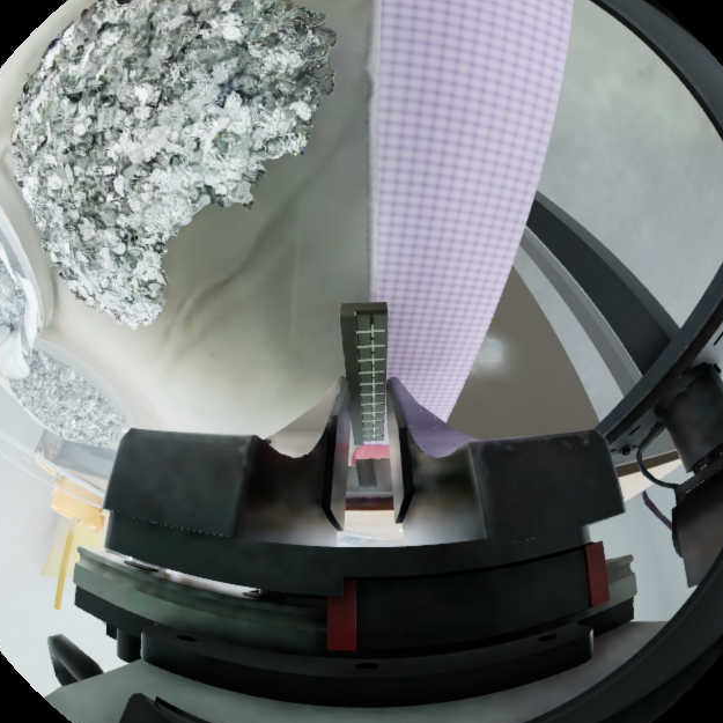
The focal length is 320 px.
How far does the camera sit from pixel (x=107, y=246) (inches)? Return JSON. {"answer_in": 3.5}
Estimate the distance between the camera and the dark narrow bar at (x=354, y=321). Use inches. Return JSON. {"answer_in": 4.4}
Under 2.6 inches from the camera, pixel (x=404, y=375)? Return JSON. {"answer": false}
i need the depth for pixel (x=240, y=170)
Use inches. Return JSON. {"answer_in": 3.1}
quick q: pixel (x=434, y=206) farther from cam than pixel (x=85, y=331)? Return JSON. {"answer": false}
